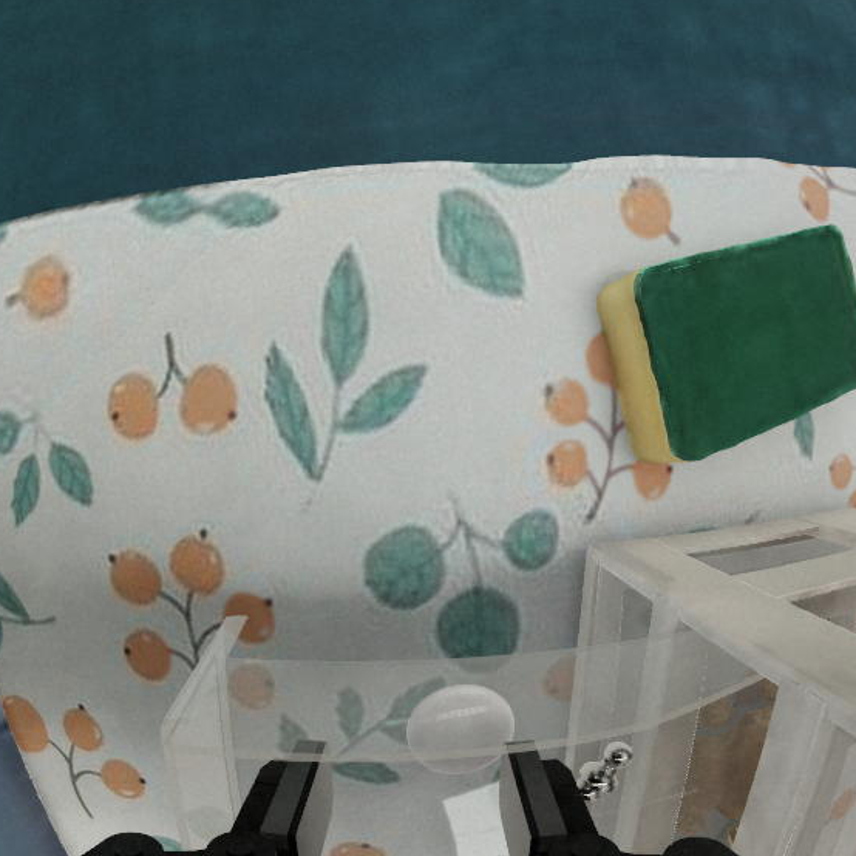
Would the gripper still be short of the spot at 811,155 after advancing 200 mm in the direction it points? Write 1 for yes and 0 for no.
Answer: 0
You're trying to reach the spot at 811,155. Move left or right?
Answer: Right, as far as I can tell.
